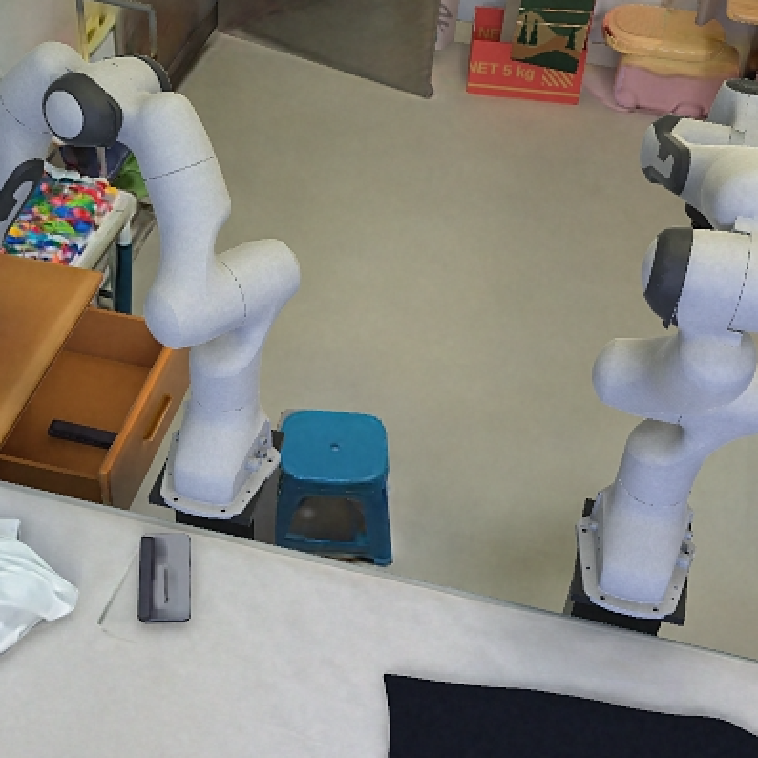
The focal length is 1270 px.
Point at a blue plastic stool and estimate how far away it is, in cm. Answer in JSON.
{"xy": [356, 468], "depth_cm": 249.4}
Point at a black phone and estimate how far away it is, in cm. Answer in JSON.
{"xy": [161, 550], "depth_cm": 194.4}
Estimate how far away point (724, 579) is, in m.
2.62
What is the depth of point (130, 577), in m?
1.93
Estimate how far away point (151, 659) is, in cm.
181.9
